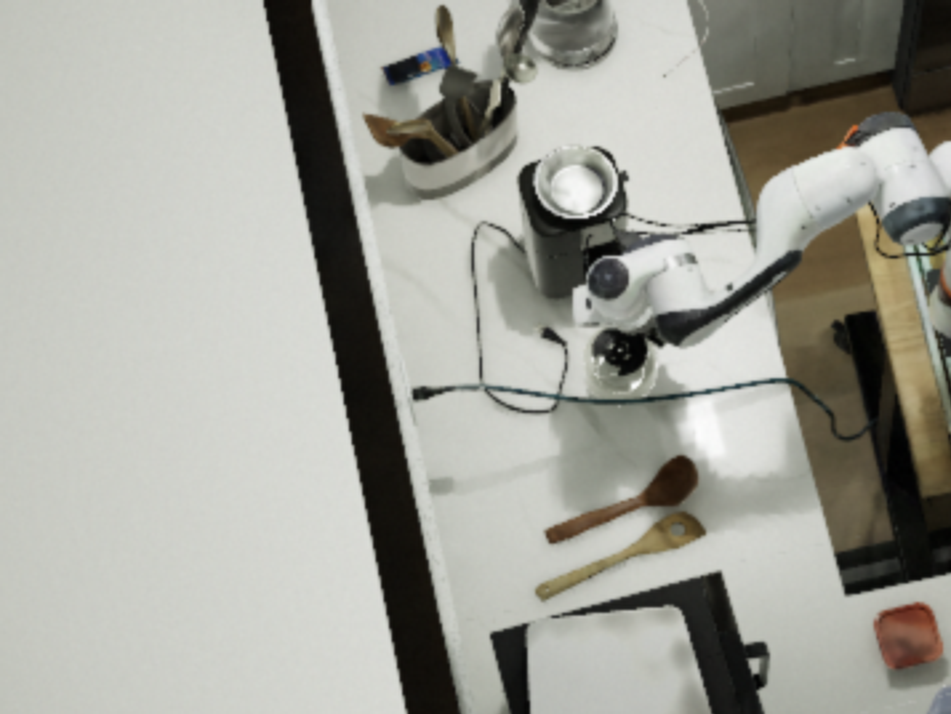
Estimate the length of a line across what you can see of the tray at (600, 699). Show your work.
True size ~ 26.0 cm
Edge pixels: (530, 713), (700, 673)
Apparent size = sqrt((700 - 530)**2 + (713 - 673)**2) = 175 px
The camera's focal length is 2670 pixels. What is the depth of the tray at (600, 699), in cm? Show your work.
Depth = focal length * true size / apparent size = 2670 * 26.0 / 175 = 396.7 cm
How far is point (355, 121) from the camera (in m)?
4.747
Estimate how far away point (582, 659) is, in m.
4.001
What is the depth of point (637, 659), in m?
4.000
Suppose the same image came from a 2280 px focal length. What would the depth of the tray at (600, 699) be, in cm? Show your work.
Depth = focal length * true size / apparent size = 2280 * 26.0 / 175 = 338.7 cm
